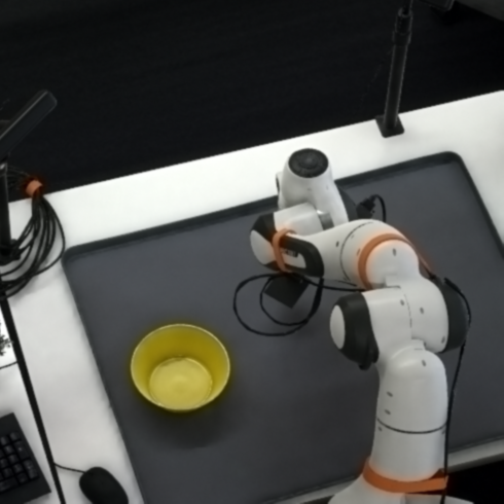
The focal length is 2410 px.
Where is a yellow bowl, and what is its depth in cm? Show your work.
Pixel: (202, 372)
Endpoints: (137, 388), (223, 345)
Apparent size = sqrt((223 - 137)^2 + (388 - 345)^2) = 96 px
Actual size ≈ 17.5 cm
Distance from the camera = focal length * actual size / apparent size = 2410 * 17.5 / 96 = 439.3 cm
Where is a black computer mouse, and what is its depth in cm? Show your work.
Pixel: (98, 489)
Endpoints: (79, 485), (121, 485)
Apparent size = 121 - 79 = 42 px
Actual size ≈ 7.5 cm
Distance from the camera = focal length * actual size / apparent size = 2410 * 7.5 / 42 = 430.4 cm
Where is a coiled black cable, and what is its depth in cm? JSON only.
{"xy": [45, 206], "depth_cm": 459.6}
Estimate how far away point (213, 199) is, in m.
4.618
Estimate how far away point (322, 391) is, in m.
4.378
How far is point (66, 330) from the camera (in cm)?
445.1
